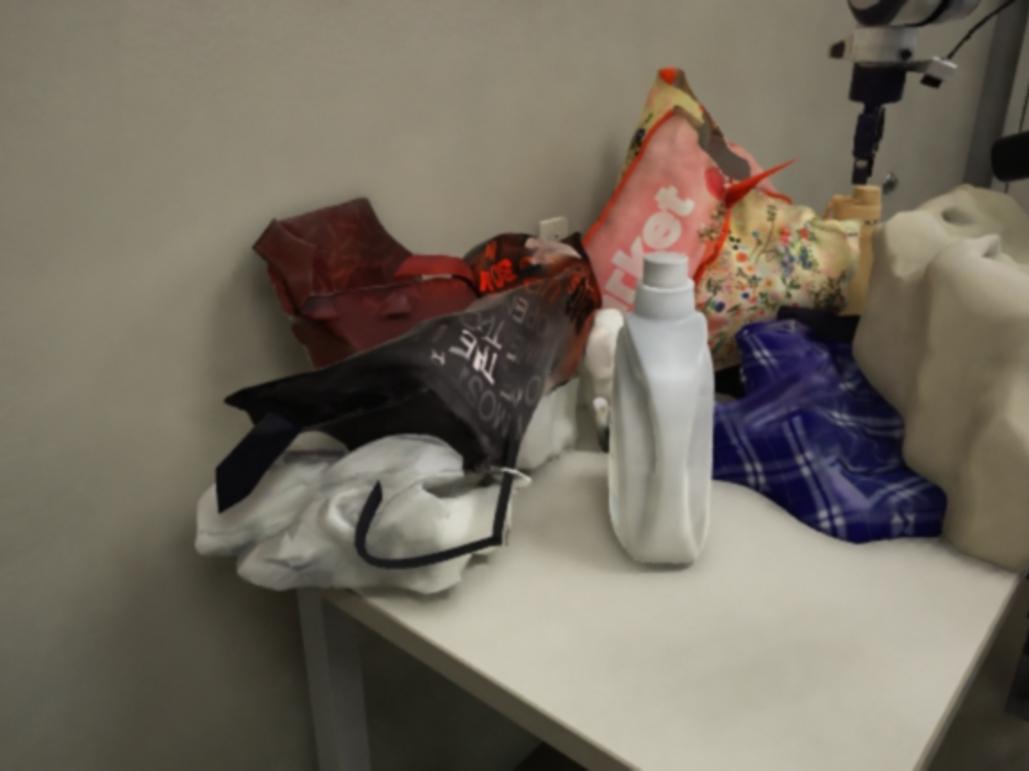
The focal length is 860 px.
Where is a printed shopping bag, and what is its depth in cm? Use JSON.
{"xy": [495, 377], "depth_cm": 83.9}
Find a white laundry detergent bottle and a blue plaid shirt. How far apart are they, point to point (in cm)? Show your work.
White laundry detergent bottle: pixel (677, 502), depth ≈ 81.6 cm
Blue plaid shirt: pixel (819, 457), depth ≈ 94.5 cm
Difference across the image ≈ 18.8 cm
Depth difference = 94.5 − 81.6 = 12.9 cm
Total distance = √(difference across the image² + depth difference²) = √(18.8² + 12.9²) = 22.8 cm
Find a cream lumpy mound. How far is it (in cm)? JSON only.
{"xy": [1020, 489], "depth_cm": 82.2}
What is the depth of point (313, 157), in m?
1.016
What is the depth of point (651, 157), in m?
1.191
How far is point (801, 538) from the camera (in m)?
0.914
